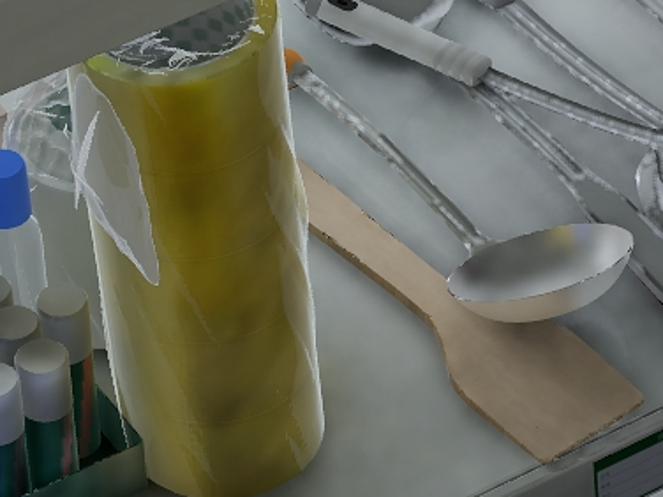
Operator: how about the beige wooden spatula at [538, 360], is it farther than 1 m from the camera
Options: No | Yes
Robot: Yes
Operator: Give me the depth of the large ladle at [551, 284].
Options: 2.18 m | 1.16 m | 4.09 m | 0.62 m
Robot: 2.18 m
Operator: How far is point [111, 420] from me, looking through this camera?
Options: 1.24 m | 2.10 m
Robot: 2.10 m
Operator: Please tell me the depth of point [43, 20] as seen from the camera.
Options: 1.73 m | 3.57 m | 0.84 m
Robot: 1.73 m
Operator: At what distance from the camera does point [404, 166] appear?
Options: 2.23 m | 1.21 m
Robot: 2.23 m
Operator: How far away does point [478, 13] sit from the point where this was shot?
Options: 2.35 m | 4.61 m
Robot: 2.35 m
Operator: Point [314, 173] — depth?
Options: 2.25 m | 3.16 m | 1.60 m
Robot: 2.25 m
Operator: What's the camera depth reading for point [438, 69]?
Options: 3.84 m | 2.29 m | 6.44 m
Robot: 2.29 m
